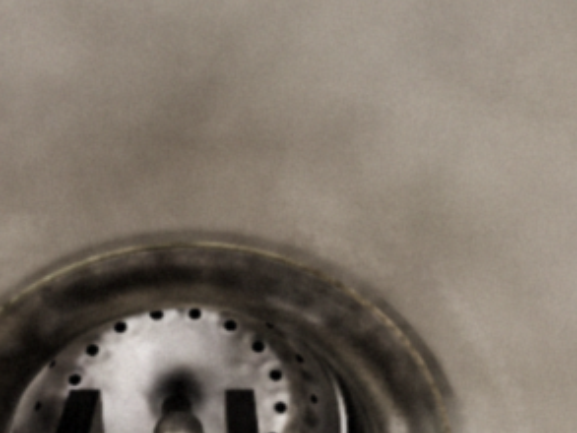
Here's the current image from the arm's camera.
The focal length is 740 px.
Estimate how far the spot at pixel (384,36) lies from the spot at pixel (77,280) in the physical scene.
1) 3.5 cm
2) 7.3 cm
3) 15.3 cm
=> 2)
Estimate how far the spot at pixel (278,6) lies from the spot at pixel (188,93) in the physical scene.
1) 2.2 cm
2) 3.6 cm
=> 1)
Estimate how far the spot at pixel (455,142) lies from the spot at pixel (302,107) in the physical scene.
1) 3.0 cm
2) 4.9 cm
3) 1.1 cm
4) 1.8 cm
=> 1)
